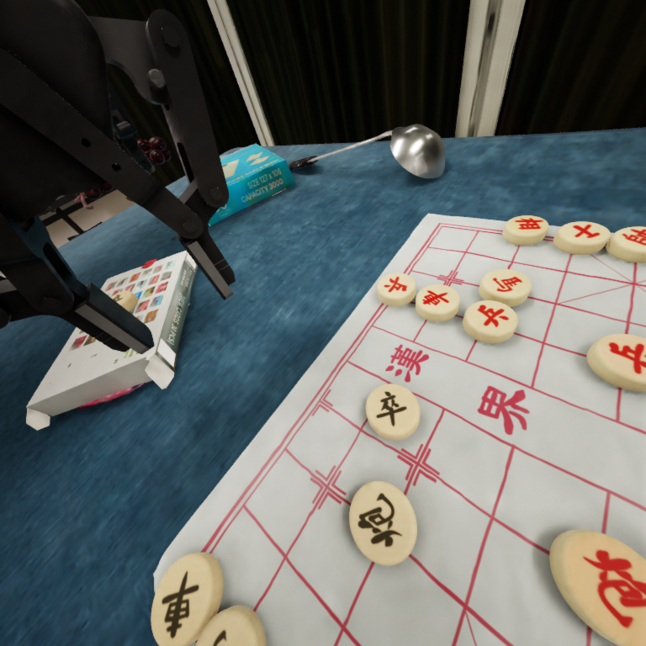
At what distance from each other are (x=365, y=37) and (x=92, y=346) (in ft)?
1.76

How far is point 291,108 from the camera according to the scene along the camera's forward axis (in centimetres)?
55.5

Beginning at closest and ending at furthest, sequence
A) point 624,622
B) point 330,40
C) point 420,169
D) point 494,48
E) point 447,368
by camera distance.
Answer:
point 624,622, point 447,368, point 420,169, point 494,48, point 330,40

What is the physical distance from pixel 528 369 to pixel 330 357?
0.339 feet

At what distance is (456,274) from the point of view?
0.17 metres

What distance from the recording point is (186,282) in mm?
245

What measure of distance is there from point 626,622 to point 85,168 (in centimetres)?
21.7

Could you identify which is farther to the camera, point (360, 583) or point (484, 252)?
point (484, 252)

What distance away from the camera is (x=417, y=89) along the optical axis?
369 millimetres

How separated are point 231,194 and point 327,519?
1.190 feet

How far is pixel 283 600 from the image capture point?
0.09 metres

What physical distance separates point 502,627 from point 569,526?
0.132 feet

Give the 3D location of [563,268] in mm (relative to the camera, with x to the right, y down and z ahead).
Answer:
(151, -34, 156)

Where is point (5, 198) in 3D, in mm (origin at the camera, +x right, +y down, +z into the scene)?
(-104, -40, 81)

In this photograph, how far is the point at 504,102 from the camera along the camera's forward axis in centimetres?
31.9

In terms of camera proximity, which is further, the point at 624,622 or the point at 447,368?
the point at 447,368

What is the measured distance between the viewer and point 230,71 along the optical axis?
0.58 meters

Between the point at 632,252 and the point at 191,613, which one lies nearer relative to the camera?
the point at 191,613

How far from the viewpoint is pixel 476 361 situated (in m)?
0.13

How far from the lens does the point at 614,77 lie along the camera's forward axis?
0.888ft

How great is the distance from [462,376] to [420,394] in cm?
2.4

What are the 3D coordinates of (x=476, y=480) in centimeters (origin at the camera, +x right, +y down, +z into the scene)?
(6.3, 6.5, 10.2)

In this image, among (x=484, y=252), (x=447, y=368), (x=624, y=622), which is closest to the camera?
(x=624, y=622)
